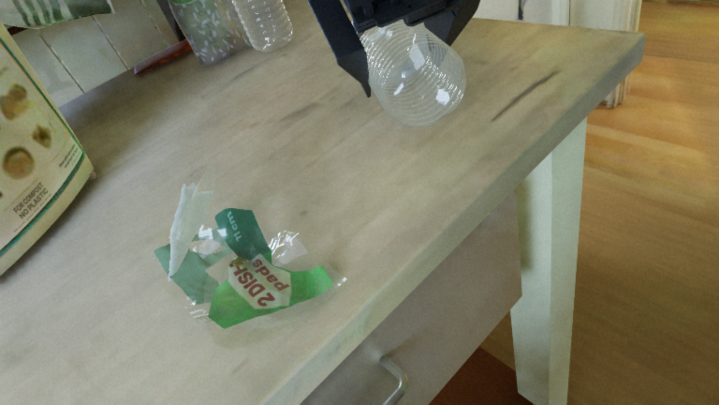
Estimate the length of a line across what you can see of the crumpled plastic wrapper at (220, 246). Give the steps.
True size ≈ 9.3 cm
Edge pixels: (178, 206), (297, 320)
Size in pixels = √((297 - 178)² + (320 - 206)²) = 165 px
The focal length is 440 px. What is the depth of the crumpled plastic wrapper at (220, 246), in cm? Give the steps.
Distance from the camera = focal length · true size / size in pixels = 440 · 9.3 / 165 = 24.8 cm
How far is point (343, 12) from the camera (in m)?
0.314
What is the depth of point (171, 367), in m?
0.252
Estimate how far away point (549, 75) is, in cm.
36.3
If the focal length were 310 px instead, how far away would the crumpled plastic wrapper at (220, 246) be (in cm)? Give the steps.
Distance from the camera = focal length · true size / size in pixels = 310 · 9.3 / 165 = 17.5 cm
